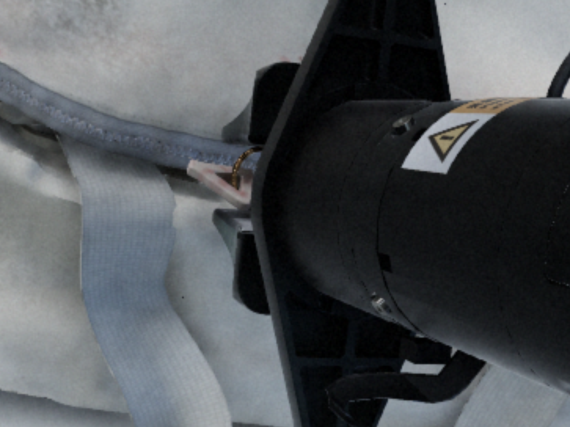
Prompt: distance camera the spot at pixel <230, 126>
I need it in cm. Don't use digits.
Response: thirty-one centimetres

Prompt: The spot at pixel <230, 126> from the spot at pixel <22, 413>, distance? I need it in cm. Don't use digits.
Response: fourteen centimetres

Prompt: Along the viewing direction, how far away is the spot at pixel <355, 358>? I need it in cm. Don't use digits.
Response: twenty-five centimetres

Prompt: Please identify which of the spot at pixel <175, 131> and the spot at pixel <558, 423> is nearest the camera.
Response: the spot at pixel <175, 131>

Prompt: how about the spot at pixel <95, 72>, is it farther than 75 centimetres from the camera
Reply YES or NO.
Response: NO

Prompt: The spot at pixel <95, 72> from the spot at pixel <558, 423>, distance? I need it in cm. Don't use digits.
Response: twenty-nine centimetres

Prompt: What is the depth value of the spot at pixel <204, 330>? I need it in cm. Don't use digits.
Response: thirty-five centimetres

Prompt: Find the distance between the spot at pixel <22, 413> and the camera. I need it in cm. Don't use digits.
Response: thirty-four centimetres

